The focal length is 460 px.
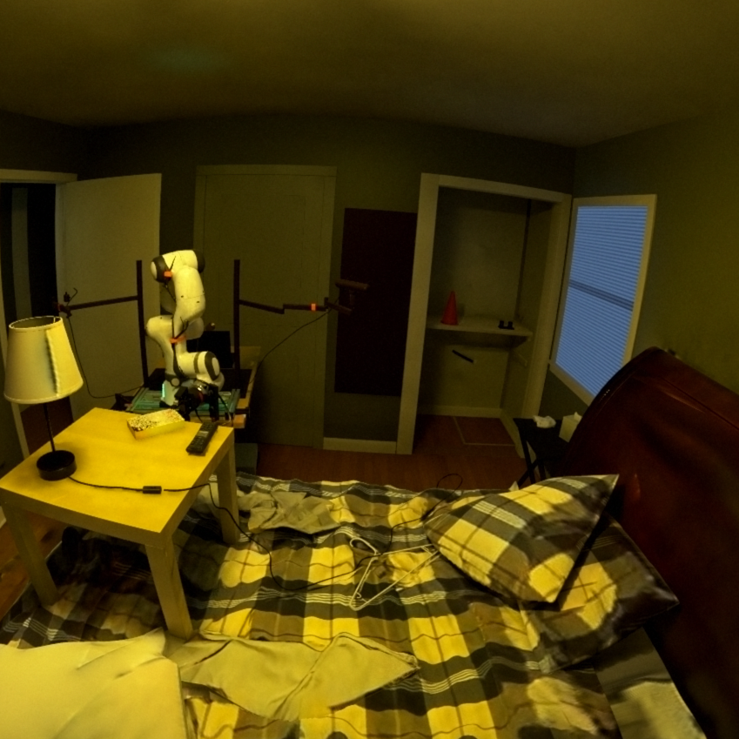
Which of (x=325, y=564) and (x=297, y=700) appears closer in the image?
(x=297, y=700)

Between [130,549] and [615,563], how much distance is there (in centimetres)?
156.6

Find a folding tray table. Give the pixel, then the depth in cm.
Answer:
(549, 440), 239.6 cm

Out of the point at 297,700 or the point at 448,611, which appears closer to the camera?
the point at 297,700

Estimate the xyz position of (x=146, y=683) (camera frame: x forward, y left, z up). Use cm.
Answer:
(79.6, 52.0, -71.8)

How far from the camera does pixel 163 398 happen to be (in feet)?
6.348

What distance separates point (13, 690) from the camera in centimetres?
63.4

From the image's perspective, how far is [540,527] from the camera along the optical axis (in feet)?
4.309

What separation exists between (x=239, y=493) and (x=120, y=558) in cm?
54.1

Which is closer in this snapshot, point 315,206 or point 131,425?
point 131,425

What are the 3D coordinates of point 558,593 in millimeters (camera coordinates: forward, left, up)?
(1125, -533, -641)

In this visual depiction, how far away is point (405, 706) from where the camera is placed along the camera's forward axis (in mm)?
916

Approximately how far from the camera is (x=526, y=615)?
1.175m

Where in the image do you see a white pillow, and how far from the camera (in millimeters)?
(36, 734), 568 millimeters

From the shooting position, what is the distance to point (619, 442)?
5.350ft

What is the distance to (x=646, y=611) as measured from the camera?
39.98 inches

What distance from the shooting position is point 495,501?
1.445m

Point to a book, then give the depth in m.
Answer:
(165, 424), 1.327 m

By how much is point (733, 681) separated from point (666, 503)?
0.653m

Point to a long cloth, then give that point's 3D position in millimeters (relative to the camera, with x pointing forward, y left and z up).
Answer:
(309, 680), at (962, 158, -776)

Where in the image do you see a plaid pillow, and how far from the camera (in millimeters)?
(531,525), 1326 millimeters

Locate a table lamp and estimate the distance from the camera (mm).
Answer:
(42,340), 894 mm

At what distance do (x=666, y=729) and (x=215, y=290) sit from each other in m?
3.381
